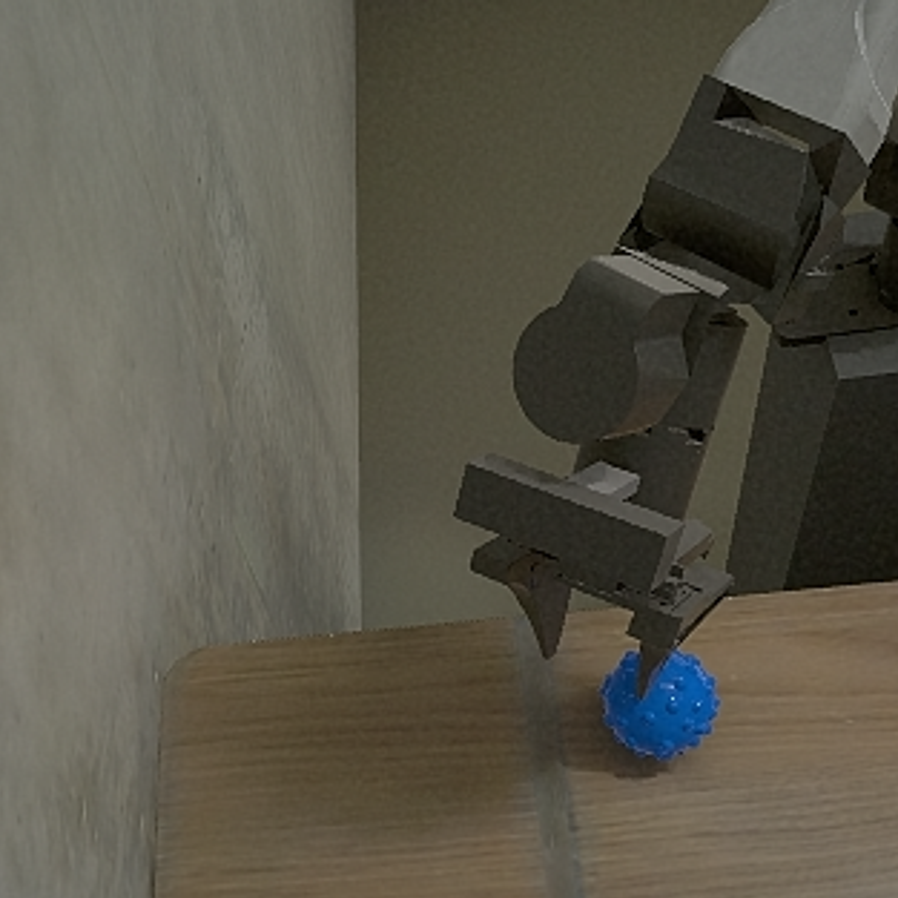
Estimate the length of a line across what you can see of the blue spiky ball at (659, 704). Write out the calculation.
Physical size ≈ 6.2 cm
Edge pixels: (605, 708), (720, 701)
Size in pixels = sqrt((720 - 605)^2 + (708 - 701)^2) = 115 px
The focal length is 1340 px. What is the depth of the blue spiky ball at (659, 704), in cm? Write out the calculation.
Depth = focal length * physical size / size in pixels = 1340 * 6.2 / 115 = 72.2 cm
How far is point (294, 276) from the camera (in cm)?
148.4
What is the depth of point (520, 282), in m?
2.09
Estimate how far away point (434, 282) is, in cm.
211.6
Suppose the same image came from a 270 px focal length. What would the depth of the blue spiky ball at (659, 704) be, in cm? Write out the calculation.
Depth = focal length * physical size / size in pixels = 270 * 6.2 / 115 = 14.6 cm
